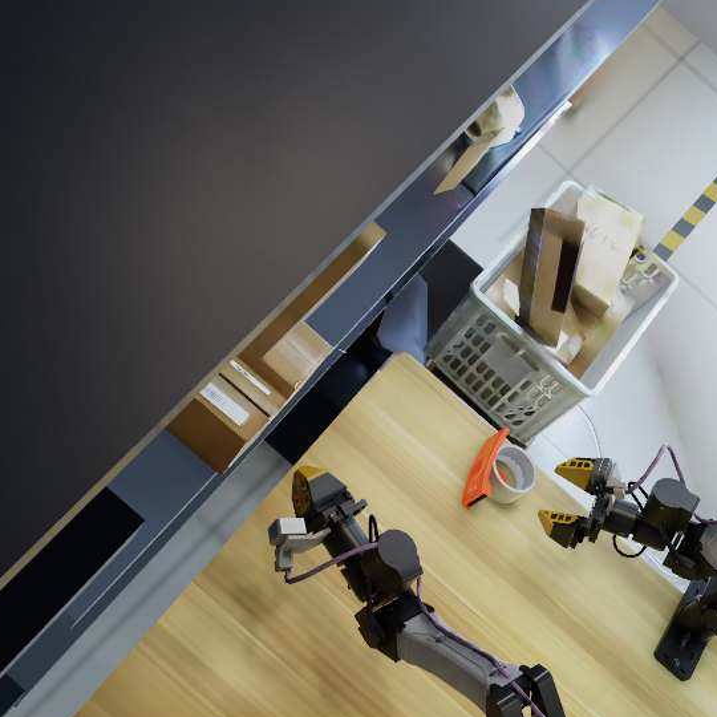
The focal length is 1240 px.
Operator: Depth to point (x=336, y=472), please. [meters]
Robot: Approx. 1.91 m
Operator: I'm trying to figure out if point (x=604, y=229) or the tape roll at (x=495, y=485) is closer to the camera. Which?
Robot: The tape roll at (x=495, y=485)
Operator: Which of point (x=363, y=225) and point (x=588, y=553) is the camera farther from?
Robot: Point (x=588, y=553)
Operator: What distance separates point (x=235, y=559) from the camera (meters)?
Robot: Approx. 1.77 m
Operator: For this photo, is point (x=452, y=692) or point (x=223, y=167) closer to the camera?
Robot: Point (x=223, y=167)
